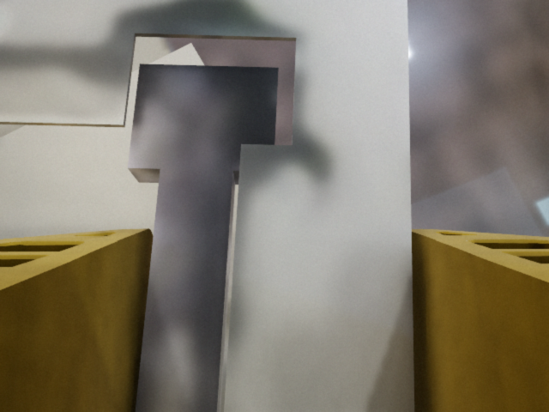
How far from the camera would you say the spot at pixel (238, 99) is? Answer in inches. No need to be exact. 3 inches.
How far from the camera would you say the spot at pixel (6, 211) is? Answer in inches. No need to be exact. 6 inches.
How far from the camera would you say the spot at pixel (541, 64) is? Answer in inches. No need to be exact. 7 inches.
